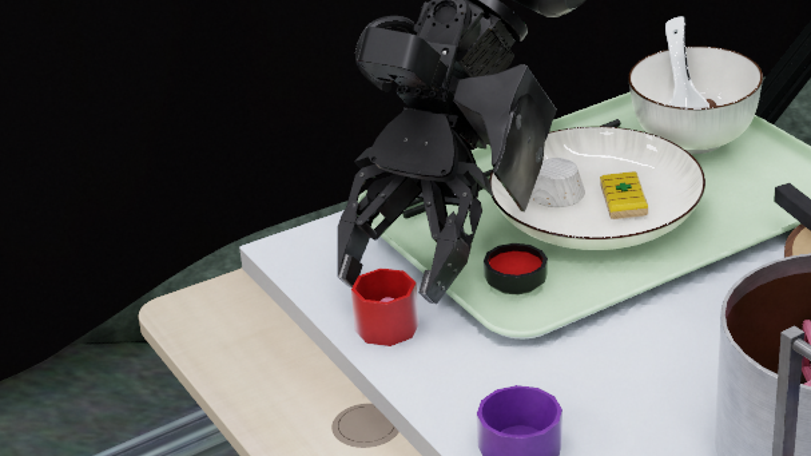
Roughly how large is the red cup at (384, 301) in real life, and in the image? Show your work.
Physical span ≈ 6.3 cm
Opposite edges: (382, 269), (387, 346)
Span in the image = √((387 − 382)² + (346 − 269)²) = 77 px
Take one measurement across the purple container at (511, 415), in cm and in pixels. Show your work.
Physical span ≈ 5.9 cm
Opposite edges: (477, 428), (562, 428)
Span in the image = 562 − 477 = 85 px
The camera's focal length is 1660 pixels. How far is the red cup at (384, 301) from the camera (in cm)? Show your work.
Distance = focal length × physical span ÷ span in the image = 1660 × 6.3 ÷ 77 = 135.8 cm
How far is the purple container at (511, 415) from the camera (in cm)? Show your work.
Distance = focal length × physical span ÷ span in the image = 1660 × 5.9 ÷ 85 = 115.2 cm
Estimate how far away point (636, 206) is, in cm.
138.3
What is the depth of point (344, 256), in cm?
129.9
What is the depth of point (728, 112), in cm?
143.1
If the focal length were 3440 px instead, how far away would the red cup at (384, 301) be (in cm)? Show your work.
Distance = focal length × physical span ÷ span in the image = 3440 × 6.3 ÷ 77 = 281.5 cm
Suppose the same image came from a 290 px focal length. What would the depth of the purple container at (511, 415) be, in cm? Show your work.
Distance = focal length × physical span ÷ span in the image = 290 × 5.9 ÷ 85 = 20.1 cm
